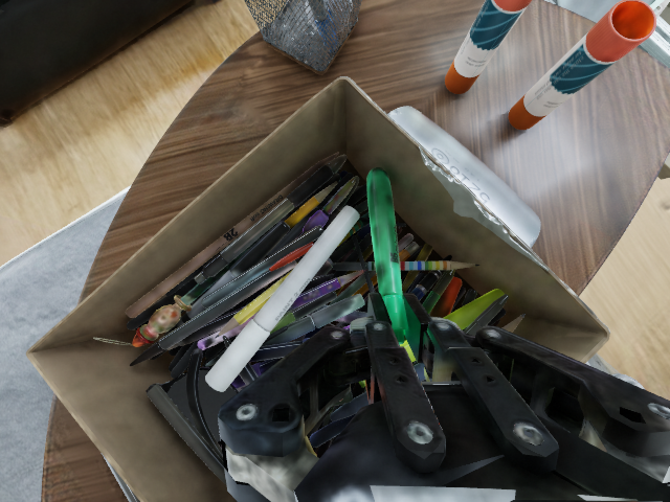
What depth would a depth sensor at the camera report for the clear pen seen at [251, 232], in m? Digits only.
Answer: 0.202
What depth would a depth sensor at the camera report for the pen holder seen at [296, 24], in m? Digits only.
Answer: 0.279
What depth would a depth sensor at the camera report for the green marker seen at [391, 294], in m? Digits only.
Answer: 0.160
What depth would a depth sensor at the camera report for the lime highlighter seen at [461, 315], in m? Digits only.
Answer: 0.201
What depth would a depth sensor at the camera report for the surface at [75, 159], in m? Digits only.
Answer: 1.283
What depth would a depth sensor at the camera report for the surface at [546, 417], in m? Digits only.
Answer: 0.101
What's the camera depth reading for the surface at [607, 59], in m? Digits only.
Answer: 0.178
